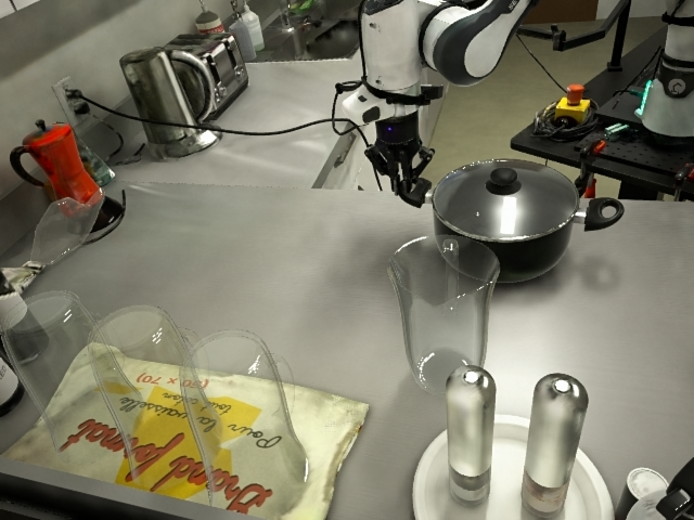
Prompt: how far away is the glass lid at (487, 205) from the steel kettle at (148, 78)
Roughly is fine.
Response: About 92 centimeters

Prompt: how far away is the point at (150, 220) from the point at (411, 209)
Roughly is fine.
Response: About 60 centimeters

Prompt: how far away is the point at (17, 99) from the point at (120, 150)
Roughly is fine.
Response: About 33 centimeters

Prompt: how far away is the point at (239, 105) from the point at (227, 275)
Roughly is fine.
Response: About 82 centimeters

